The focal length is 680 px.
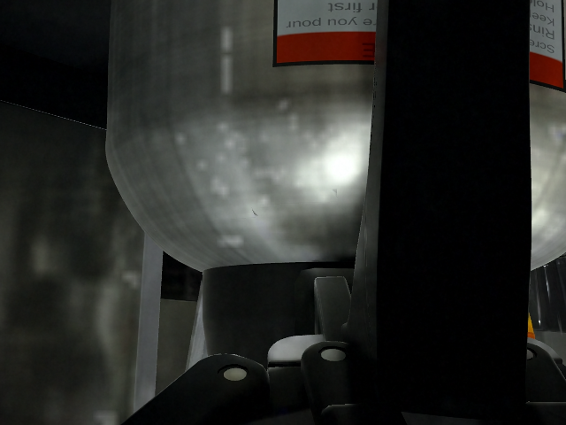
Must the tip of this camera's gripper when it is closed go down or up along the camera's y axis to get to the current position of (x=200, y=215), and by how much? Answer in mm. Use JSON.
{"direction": "up", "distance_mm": 24}

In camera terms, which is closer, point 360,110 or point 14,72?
point 360,110

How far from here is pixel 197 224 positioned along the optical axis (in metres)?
0.178

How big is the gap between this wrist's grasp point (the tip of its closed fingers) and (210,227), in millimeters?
49

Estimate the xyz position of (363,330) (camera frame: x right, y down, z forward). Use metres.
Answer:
(0.014, 0.020, 0.116)

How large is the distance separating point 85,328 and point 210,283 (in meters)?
0.205

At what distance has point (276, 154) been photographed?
15.6 cm

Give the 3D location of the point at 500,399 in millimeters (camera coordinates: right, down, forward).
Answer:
(35, 30, 108)

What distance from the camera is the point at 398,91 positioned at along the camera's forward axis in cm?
10.8

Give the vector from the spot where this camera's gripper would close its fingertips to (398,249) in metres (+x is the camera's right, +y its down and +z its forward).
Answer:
(-0.007, -0.019, -0.064)

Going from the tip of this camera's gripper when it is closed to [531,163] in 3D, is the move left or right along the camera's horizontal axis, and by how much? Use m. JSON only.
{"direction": "right", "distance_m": 0.033}

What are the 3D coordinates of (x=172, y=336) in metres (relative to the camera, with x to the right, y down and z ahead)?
(-0.123, 0.138, 0.760)

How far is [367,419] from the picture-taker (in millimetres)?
98

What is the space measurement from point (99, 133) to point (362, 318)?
1.068ft

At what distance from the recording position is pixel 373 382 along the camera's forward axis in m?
0.111

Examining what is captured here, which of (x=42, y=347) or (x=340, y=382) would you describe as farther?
(x=42, y=347)

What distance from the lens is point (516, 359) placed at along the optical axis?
10.9cm

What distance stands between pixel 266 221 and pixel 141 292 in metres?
0.261

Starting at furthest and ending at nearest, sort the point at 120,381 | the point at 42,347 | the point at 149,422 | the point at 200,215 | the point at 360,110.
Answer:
the point at 120,381 > the point at 42,347 > the point at 200,215 > the point at 360,110 > the point at 149,422

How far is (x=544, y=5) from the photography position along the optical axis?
0.158 metres

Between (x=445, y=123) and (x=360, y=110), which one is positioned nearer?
(x=445, y=123)

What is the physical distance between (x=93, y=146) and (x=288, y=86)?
0.280m

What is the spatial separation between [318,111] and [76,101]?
0.286 m

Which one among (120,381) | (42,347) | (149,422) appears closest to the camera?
(149,422)

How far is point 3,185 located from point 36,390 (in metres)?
0.110

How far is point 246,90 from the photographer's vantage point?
15.5 cm

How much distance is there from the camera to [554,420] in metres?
0.099
